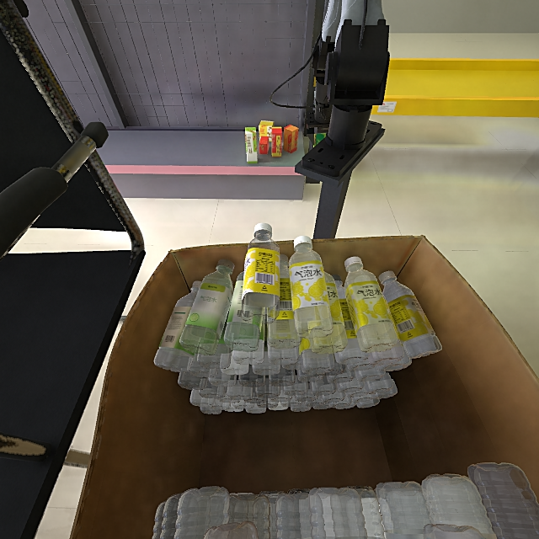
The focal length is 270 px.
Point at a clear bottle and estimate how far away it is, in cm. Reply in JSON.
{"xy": [253, 304], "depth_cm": 37.2}
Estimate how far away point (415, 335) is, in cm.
47.1
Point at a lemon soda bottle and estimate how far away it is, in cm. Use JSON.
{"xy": [316, 320], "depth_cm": 36.1}
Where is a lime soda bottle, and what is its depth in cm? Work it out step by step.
Position in the image: (211, 310)
Endpoints: (195, 352), (226, 259)
Apparent span = sqrt((226 - 195)^2 + (352 - 259)^2) = 98 px
Real span: about 16.9 cm
Distance from the camera = focal length * real span / apparent span = 270 * 16.9 / 98 = 46.6 cm
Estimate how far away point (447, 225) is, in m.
1.155
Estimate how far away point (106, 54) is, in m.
1.162
